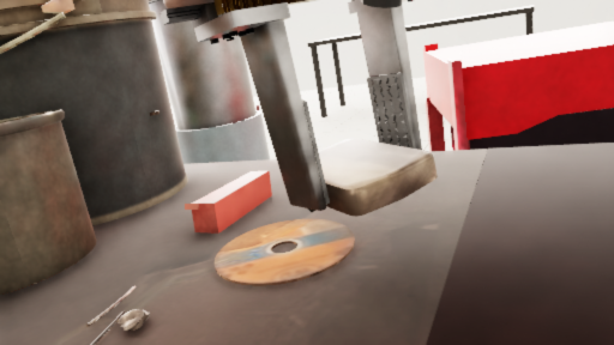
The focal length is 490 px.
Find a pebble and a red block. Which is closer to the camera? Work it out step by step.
Pebble: at (131, 316), depth ~ 25.5 cm
Red block: at (241, 195), depth ~ 38.8 cm
Depths: 25.5 < 38.8
Closer: pebble
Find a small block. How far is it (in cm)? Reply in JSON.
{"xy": [368, 188], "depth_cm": 21.8}
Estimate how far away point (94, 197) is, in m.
0.42
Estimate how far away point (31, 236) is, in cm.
32.4
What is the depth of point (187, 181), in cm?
51.8
